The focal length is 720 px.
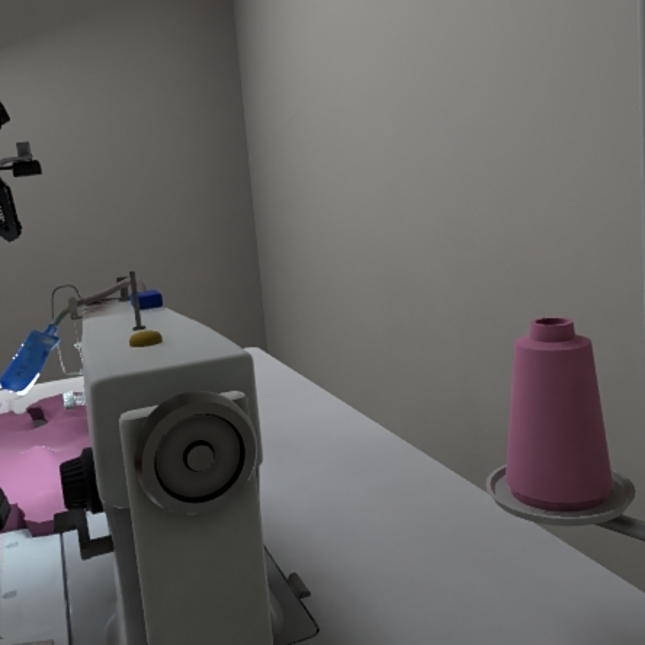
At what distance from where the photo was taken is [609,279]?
1.212 meters

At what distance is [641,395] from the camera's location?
1.191 meters

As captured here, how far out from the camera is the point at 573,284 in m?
1.297

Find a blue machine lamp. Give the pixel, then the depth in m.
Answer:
(34, 355), 0.751 m

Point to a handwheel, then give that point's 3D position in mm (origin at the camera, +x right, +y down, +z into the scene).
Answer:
(182, 452), at (-85, 79, 444)

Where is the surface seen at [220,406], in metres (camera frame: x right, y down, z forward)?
(-0.063, 0.050, 0.443)

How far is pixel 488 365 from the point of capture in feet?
5.236

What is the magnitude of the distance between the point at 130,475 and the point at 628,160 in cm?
96.9

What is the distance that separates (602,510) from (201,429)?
268 millimetres

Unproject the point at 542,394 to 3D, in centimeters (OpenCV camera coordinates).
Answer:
(14.5, 4.7, 47.8)

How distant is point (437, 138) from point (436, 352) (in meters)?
0.525

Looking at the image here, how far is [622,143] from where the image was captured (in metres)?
1.134

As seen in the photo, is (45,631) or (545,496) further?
(45,631)

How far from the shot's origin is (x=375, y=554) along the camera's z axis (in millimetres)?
669

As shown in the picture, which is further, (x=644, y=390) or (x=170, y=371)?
(x=644, y=390)

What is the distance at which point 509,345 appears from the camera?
4.960 ft

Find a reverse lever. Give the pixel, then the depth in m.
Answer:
(95, 546), 0.509 m

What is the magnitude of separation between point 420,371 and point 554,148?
2.545 feet

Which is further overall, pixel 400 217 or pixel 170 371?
pixel 400 217

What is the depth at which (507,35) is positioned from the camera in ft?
4.423
